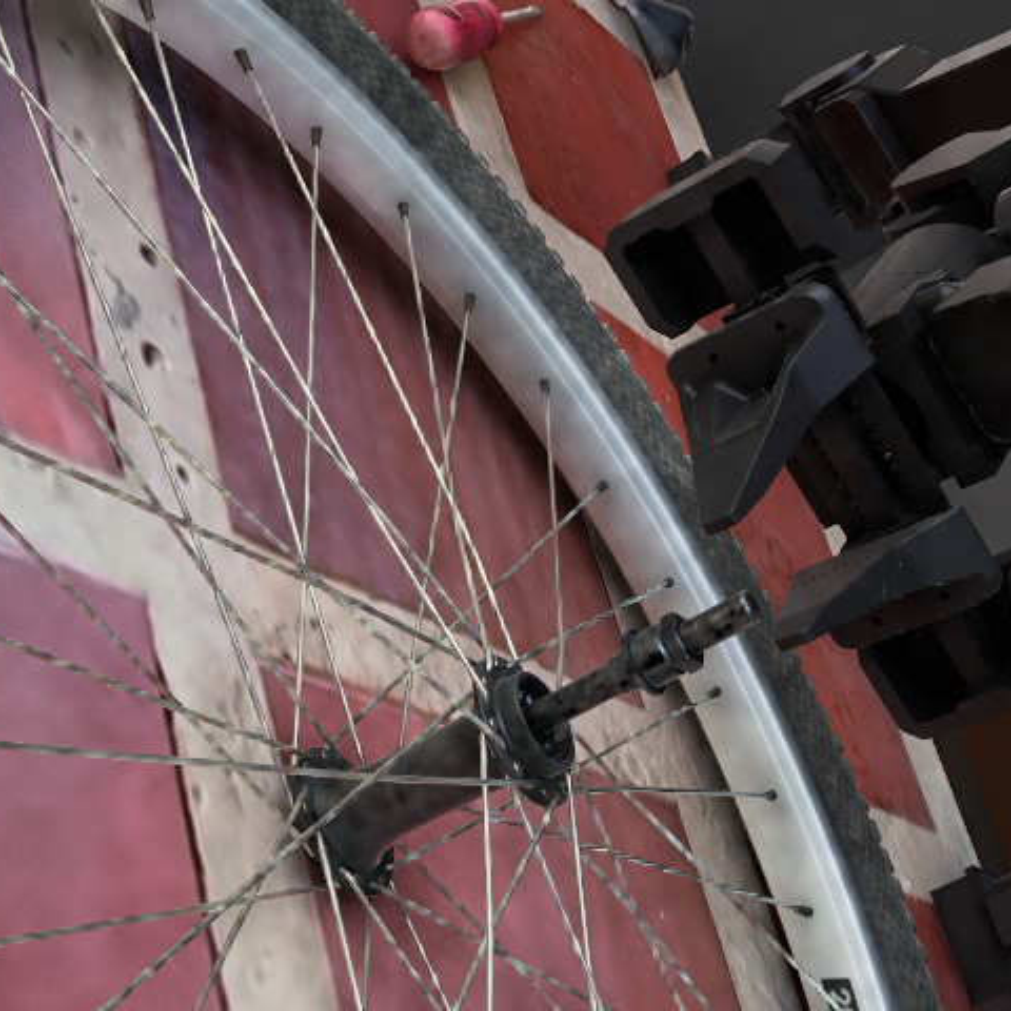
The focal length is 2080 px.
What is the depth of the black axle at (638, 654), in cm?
54.1
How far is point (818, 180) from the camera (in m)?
1.19
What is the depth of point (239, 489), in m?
0.63
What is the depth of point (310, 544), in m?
0.66
